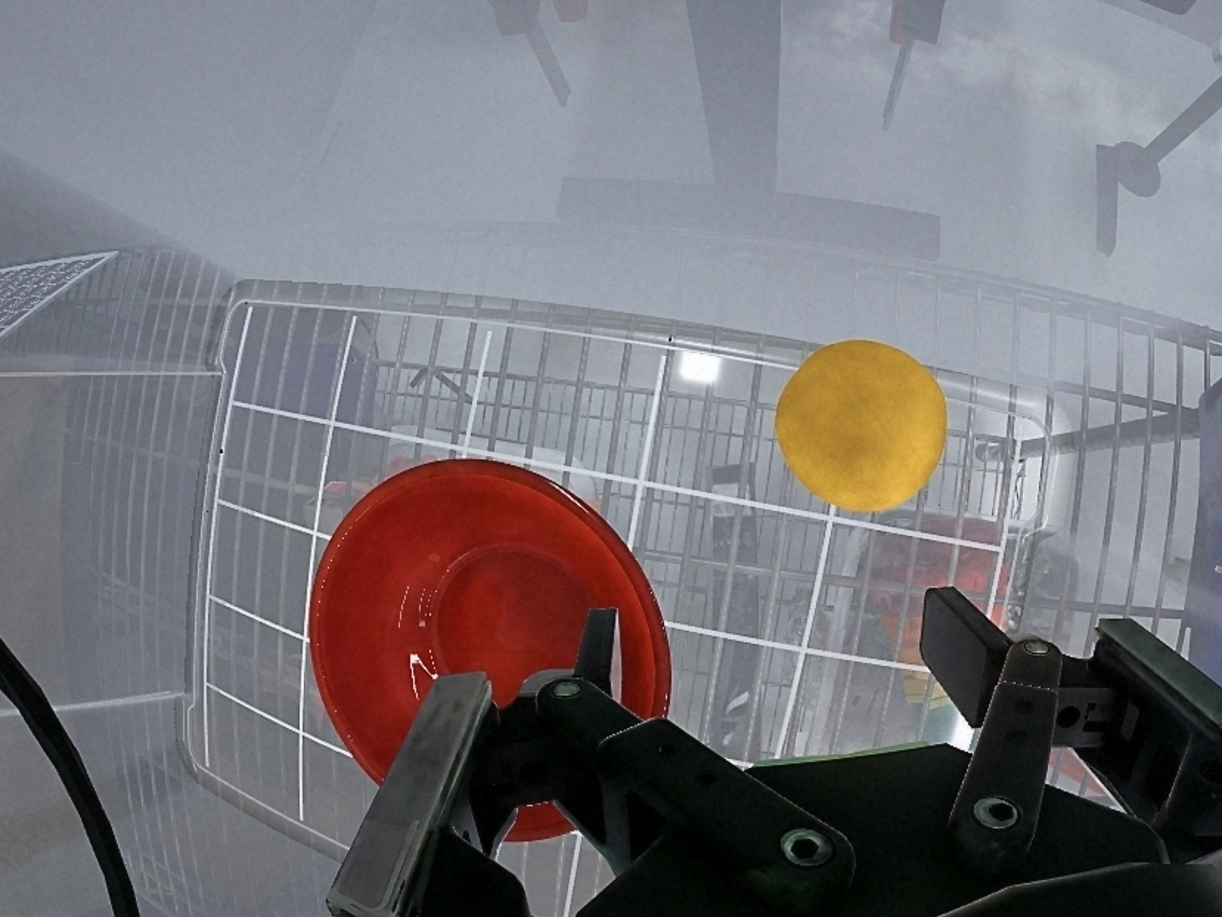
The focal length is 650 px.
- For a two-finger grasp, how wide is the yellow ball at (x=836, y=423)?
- 6.5 cm.
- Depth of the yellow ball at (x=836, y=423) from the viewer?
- 21.6 cm.
